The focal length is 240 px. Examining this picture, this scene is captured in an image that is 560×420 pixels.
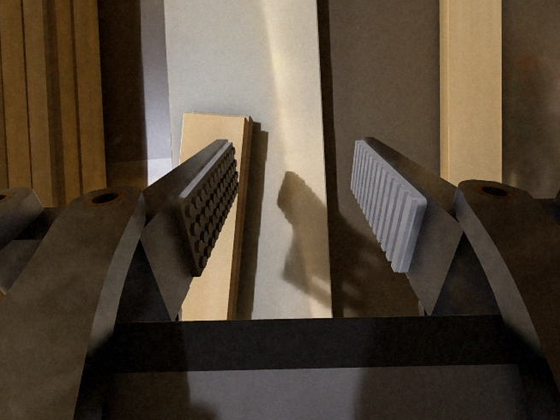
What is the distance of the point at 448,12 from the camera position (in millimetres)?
142

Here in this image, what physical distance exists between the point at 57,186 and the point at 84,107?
52mm

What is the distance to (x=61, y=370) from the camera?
1.9 centimetres

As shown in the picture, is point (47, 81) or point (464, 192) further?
point (47, 81)

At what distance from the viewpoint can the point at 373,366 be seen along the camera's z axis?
0.072 ft

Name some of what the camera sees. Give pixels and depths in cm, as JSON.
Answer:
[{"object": "strip", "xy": [44, 183], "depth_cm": 13.4}]

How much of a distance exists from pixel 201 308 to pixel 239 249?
3.6 centimetres

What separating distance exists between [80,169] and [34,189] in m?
0.031

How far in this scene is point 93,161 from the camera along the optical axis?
164mm

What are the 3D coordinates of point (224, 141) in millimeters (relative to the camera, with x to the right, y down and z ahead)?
(-22, -27, 96)

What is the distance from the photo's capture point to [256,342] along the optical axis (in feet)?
0.081

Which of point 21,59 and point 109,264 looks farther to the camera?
point 21,59

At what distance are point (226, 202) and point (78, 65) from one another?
5.91 inches

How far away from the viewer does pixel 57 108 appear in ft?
0.479

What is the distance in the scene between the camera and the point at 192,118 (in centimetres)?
13.0

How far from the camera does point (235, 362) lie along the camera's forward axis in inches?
0.92

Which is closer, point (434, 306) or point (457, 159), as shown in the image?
point (434, 306)

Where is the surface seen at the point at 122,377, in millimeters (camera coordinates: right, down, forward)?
(-14, 15, 23)
